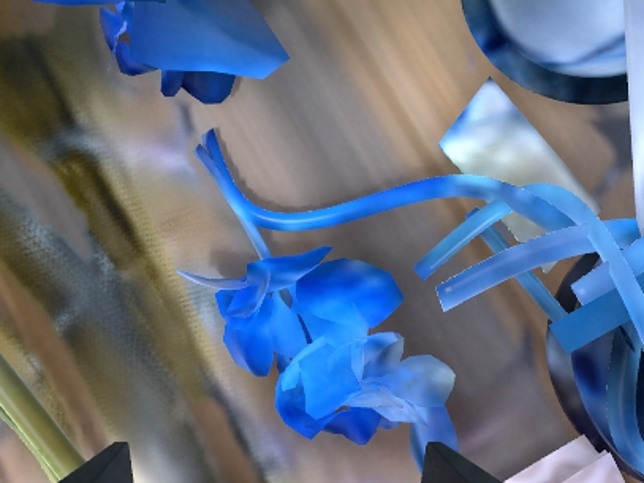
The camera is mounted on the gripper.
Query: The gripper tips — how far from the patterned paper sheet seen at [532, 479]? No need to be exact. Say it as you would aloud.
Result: Nine centimetres.
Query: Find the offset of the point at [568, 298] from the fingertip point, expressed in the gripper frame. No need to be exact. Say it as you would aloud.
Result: Right: nine centimetres, up: one centimetre, forward: six centimetres.
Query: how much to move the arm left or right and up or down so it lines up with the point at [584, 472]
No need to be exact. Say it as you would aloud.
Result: Right: nine centimetres, down: three centimetres.
